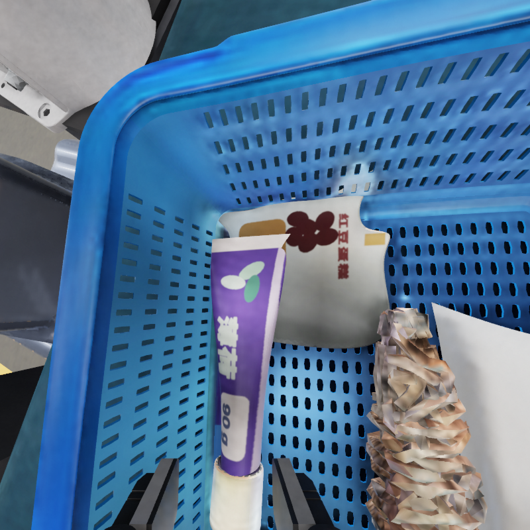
Q: Could you tell me how far to the left or right the shaggy beige cylinder at [415, 398] is from the fingers in cm?
A: right by 8.4
Q: The blue basket at [179, 158] right of the gripper? True or false?
A: false
Q: How far across, left or right, is the purple toothpaste tube at [238, 279] from the jaws in cm?
A: right by 0.7
Q: Please tell me how far I should go up or down in the gripper's own frame to center on the surface at [50, 334]. (Unit: cm)
A: up by 3.0
Q: Along the approach vector, what's the offset from the TCP to the shaggy beige cylinder at [415, 398] in cm? Just the number.
A: 0.8
Q: How far away from the viewer does the purple toothpaste tube at [238, 279] sit in cm? Just the number.
A: 17.2
Q: How far above or below the gripper's pointing line is the purple toothpaste tube at [238, 279] in the wrist camera image in cm?
A: up by 9.0
